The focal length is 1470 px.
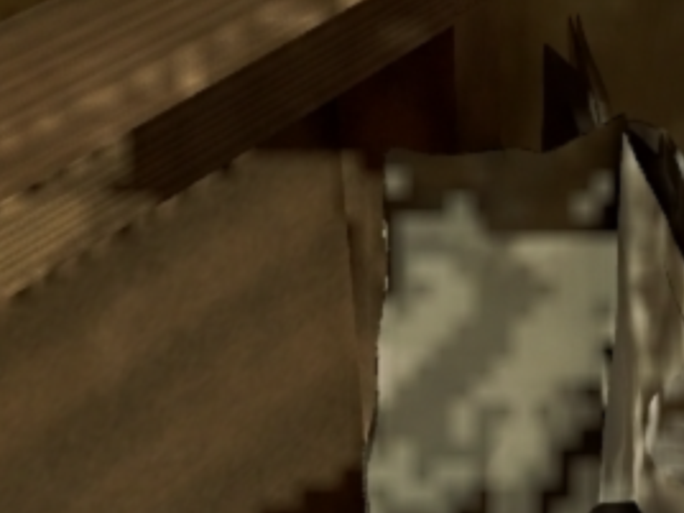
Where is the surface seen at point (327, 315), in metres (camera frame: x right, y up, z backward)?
(-0.002, -0.007, -0.179)

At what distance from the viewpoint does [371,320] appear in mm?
181

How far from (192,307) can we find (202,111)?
0.04m

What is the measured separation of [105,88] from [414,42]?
34 mm

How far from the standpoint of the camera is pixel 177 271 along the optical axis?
0.508 feet

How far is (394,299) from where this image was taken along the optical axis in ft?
0.51

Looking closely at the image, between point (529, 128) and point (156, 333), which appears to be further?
point (529, 128)

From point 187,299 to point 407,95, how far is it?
32mm

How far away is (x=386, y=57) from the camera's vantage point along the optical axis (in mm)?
141

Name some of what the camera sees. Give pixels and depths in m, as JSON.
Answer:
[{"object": "wooden tray", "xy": [123, 59], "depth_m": 0.129}]

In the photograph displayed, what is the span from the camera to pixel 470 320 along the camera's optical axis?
161 mm

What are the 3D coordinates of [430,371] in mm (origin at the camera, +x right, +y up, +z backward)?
(10, -13, -163)

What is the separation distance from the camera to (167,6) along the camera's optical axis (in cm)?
13.7

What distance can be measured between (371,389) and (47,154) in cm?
8.1

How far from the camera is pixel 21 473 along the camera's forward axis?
147 mm

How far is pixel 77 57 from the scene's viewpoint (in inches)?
5.11
